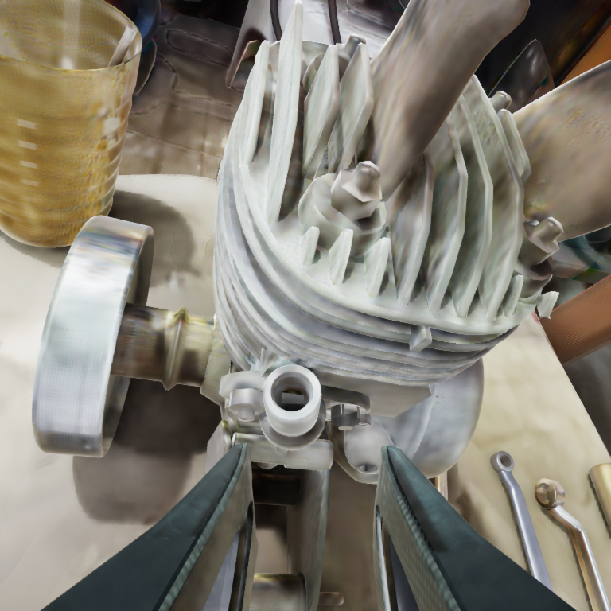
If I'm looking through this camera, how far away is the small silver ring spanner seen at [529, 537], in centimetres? 33
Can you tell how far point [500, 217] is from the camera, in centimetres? 12
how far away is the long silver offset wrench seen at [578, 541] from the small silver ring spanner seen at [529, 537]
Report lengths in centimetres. 5
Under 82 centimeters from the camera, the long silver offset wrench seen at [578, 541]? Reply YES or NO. YES
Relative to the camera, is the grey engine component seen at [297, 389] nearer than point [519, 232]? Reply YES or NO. NO
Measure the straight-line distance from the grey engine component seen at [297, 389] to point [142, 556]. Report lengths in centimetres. 9
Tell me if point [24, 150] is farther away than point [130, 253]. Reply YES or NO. YES
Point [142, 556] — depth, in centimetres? 6
